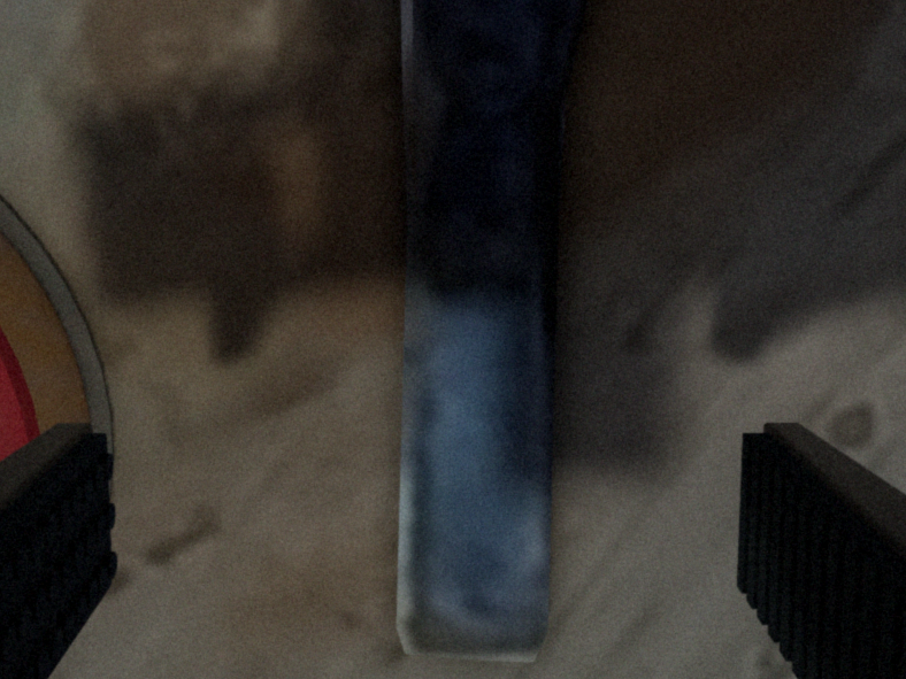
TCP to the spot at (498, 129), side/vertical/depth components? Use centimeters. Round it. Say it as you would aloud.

right one centimetre, up four centimetres, forward three centimetres

